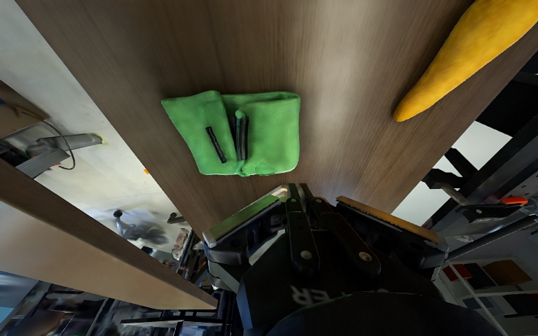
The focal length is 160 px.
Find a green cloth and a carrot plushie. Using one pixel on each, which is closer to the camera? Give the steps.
Green cloth: pixel (273, 136), depth ≈ 17.4 cm
Carrot plushie: pixel (467, 54), depth ≈ 12.4 cm
Comparison: 12.4 < 17.4
Closer to the camera: carrot plushie
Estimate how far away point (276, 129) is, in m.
0.168
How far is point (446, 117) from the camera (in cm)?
19.2
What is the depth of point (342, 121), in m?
0.193
